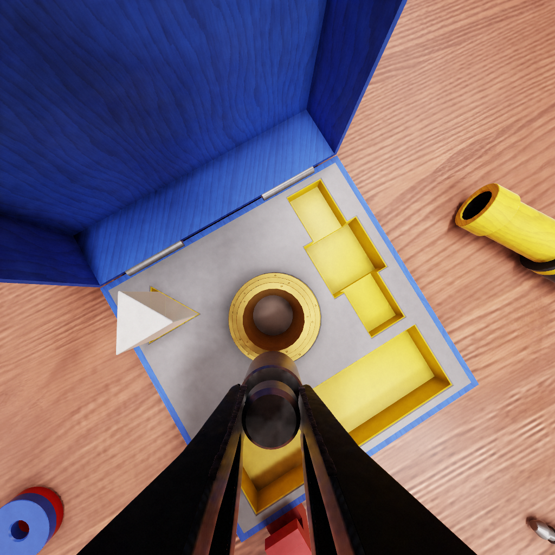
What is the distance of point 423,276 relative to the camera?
0.18 metres

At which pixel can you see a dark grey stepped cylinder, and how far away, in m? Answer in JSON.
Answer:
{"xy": [279, 427], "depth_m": 0.073}

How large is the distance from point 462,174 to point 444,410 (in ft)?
0.61

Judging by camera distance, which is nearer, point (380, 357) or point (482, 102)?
point (380, 357)

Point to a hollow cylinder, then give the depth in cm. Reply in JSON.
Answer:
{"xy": [264, 313], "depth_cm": 16.2}

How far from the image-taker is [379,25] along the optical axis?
0.283 feet

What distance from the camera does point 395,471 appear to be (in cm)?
17.4

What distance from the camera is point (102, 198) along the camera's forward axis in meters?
0.13

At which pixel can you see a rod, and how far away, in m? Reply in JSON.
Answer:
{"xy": [548, 533], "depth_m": 0.165}

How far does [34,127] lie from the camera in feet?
0.28

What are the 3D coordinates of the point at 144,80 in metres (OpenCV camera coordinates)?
(-0.052, -0.077, 0.091)

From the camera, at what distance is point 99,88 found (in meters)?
0.09

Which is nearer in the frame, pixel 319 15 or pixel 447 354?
pixel 319 15

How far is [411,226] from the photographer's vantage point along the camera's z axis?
0.614ft

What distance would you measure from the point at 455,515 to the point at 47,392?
1.027 ft

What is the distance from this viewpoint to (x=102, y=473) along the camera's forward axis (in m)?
0.17

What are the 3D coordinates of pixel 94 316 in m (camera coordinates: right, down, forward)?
(-0.136, 0.029, 0.174)

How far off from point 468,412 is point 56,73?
0.29 meters

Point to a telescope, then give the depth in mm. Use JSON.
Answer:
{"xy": [505, 215], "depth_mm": 153}

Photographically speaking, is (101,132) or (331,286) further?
(331,286)

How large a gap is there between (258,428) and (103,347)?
6.21 inches
